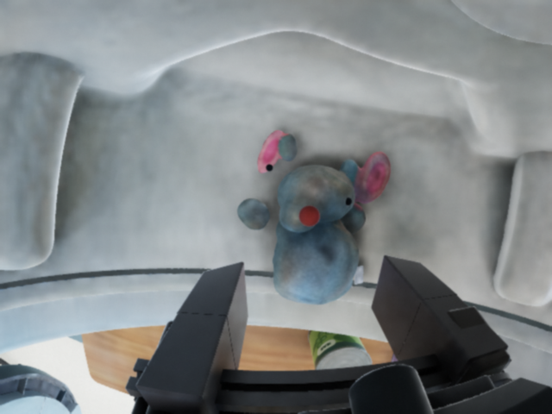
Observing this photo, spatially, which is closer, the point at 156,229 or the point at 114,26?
the point at 114,26

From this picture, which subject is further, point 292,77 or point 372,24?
point 292,77

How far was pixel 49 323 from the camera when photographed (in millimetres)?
84

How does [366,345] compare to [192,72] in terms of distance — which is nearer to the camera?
[192,72]

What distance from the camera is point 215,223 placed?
4.51 inches

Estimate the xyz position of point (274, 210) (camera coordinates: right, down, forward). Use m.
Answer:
(-0.001, 0.002, 0.120)

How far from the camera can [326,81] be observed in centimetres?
8.4

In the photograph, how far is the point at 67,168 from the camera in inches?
2.87

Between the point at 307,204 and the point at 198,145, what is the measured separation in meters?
0.048

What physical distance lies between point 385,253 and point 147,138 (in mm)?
111

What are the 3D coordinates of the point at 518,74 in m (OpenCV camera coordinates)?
(0.039, -0.022, 0.029)

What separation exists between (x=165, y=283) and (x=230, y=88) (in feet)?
0.276

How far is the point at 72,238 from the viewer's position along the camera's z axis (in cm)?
8.0

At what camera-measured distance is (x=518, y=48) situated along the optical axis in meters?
0.023

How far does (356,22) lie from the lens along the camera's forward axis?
0.031 m

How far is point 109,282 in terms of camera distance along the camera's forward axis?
0.309 ft

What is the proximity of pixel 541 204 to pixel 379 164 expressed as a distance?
0.066 metres
